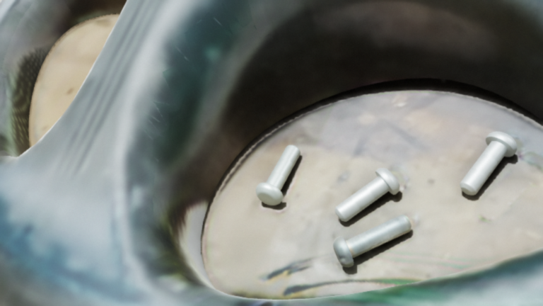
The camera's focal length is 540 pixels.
what is distance of the bolt at pixel 289,159 to the camera
Reply in plain English.
19.3 centimeters.

Work out how far the surface at 462,295 is from the camera's viewpoint. Reply in plain English.
It's roughly 12.3 centimeters from the lens.

Now determine: the surface at 88,258 or the surface at 463,125, which is farther from the camera? Reply in plain English.
It's the surface at 463,125.

how much further is the surface at 389,55 than the surface at 325,295 from the cam
Reply in plain English.
2.8 centimeters, approximately.

What's the depth of the surface at 336,211 in this frame? Reply in plain English.
That's 17.3 centimeters.

Depth reading at the surface at 459,299? Reply in plain English.
About 12.3 centimeters.

